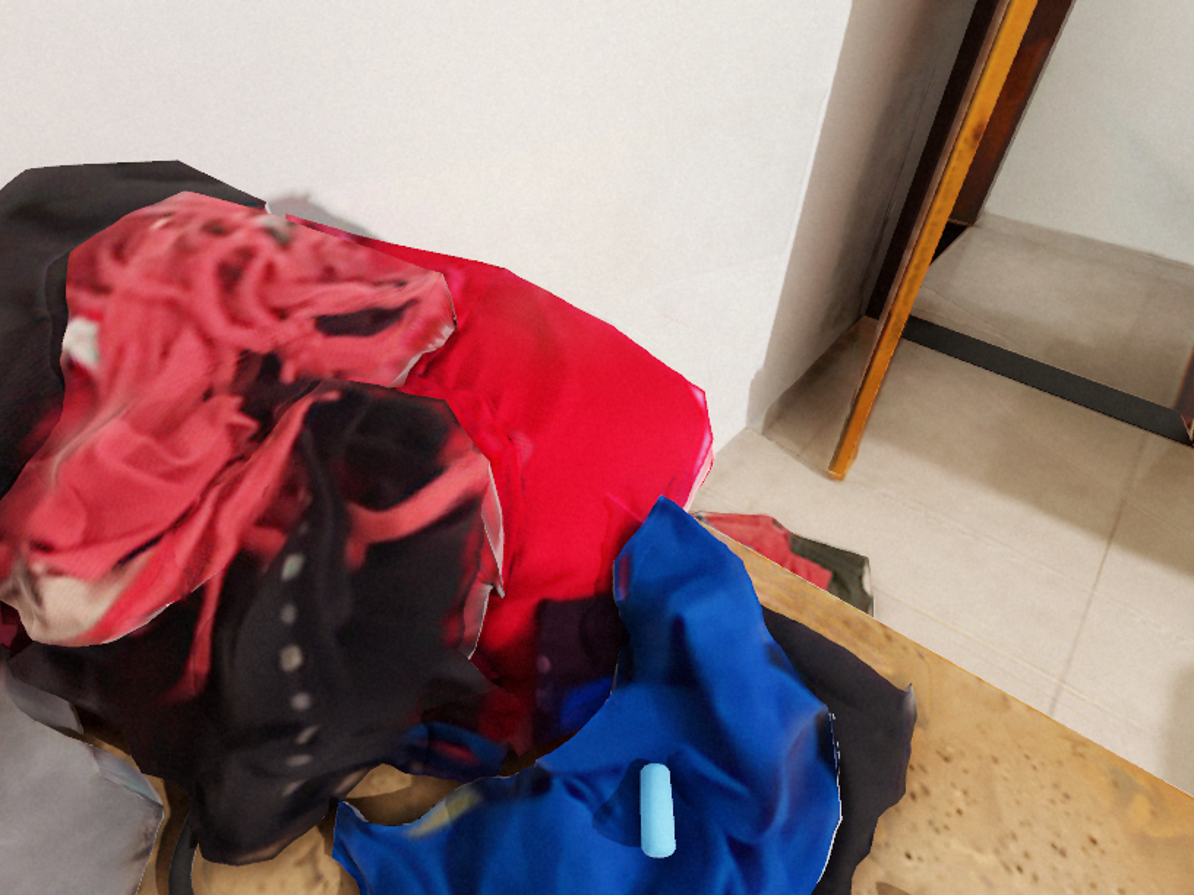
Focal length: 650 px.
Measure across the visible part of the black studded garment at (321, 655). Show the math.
True span ≈ 14.7 cm
Edge pixels: (177, 786), (498, 497)
Apparent span = √((498 − 177)² + (786 − 497)²) = 432 px
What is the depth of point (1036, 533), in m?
1.386
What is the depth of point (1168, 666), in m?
1.167
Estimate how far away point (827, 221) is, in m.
1.382
